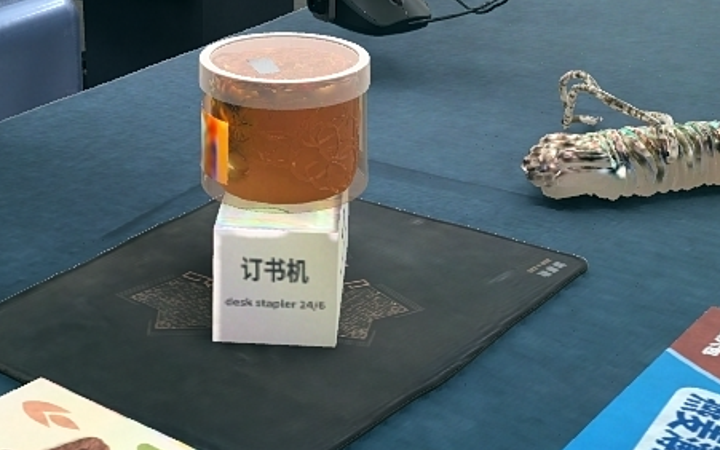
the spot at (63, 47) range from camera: 134cm
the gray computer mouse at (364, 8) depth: 113cm
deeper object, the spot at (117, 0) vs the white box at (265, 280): the spot at (117, 0)
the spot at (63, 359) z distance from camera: 76cm
